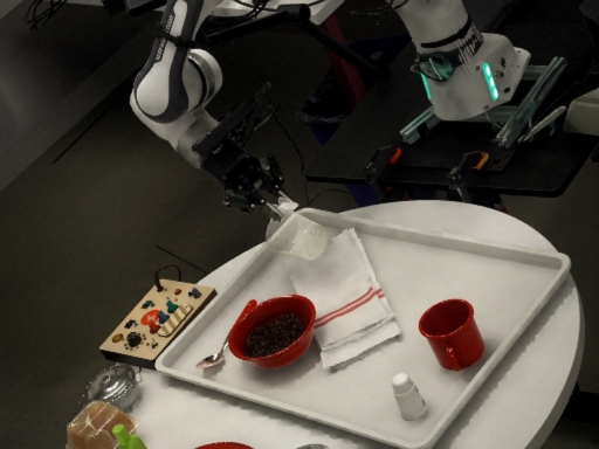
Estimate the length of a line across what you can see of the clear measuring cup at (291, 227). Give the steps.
Real size ≈ 10.4 cm
Edge pixels: (269, 222), (326, 237)
Size in pixels = √((326 - 269)² + (237 - 222)²) = 59 px
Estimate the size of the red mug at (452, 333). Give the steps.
Real size ≈ 11.5 cm
Edge pixels: (437, 302), (469, 366)
Size in pixels = √((469 - 437)² + (366 - 302)²) = 72 px
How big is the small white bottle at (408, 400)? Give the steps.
Real size ≈ 7.7 cm
Edge pixels: (396, 375), (417, 418)
Size in pixels = √((417 - 396)² + (418 - 375)²) = 48 px
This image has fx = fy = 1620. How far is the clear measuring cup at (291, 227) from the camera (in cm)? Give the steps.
Distance = focal length × real size / size in pixels = 1620 × 10.4 / 59 = 285.6 cm
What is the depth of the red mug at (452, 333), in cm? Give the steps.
Distance = focal length × real size / size in pixels = 1620 × 11.5 / 72 = 258.8 cm
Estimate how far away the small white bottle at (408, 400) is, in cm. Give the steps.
Distance = focal length × real size / size in pixels = 1620 × 7.7 / 48 = 259.9 cm
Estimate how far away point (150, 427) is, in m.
2.804
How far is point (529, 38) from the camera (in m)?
3.272
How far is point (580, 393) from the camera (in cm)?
342.2
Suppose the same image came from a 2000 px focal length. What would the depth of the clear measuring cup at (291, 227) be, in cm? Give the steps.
Distance = focal length × real size / size in pixels = 2000 × 10.4 / 59 = 352.5 cm
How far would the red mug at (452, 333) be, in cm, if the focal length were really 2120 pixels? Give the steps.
Distance = focal length × real size / size in pixels = 2120 × 11.5 / 72 = 338.6 cm
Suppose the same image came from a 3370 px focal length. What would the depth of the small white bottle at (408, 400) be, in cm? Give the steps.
Distance = focal length × real size / size in pixels = 3370 × 7.7 / 48 = 540.6 cm
